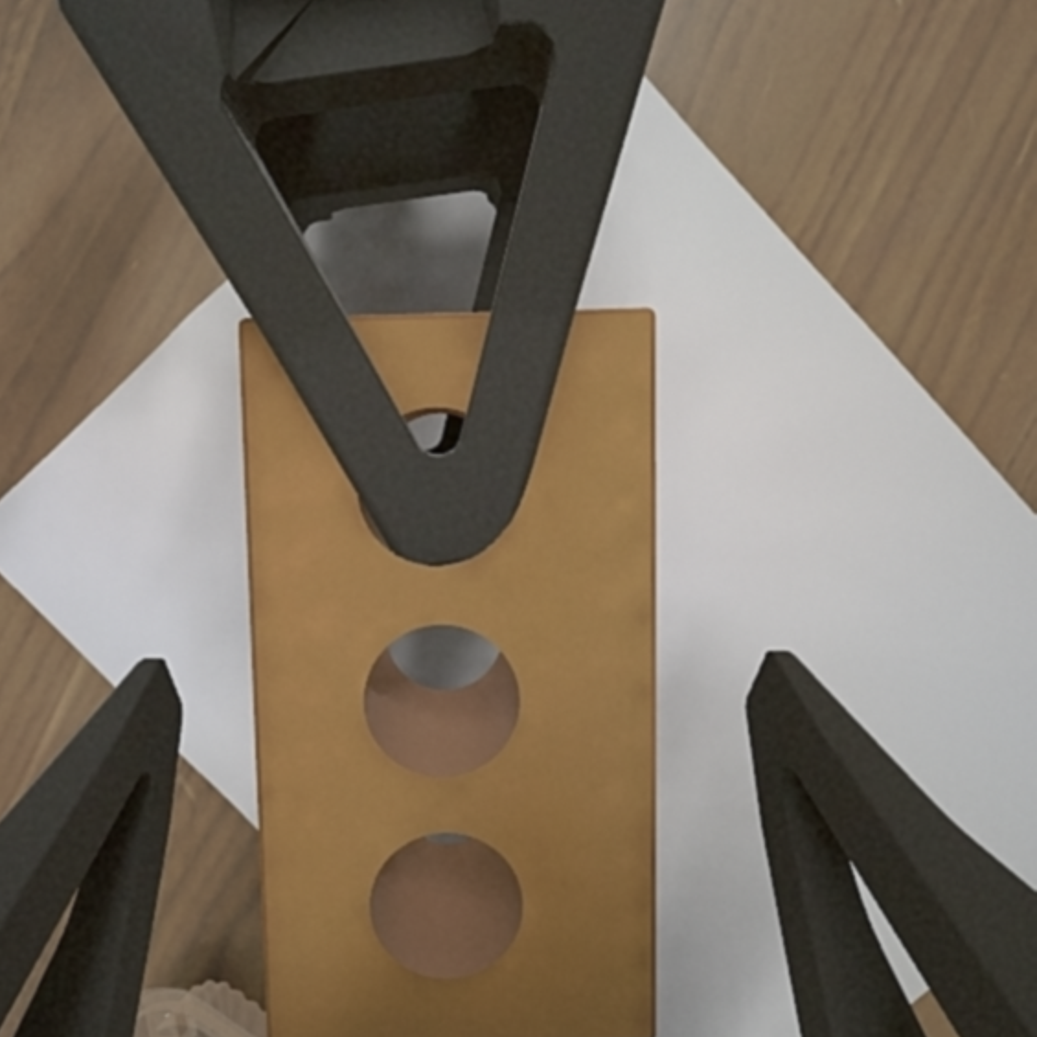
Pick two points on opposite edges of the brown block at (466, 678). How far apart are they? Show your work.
True size ≈ 5.3 cm
Edge pixels: (251, 683), (656, 674)
Size in pixels = √((656 − 251)² + (683 − 674)²) = 405 px
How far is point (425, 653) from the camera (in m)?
0.239
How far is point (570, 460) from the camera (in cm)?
11.1
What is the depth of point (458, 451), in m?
0.109
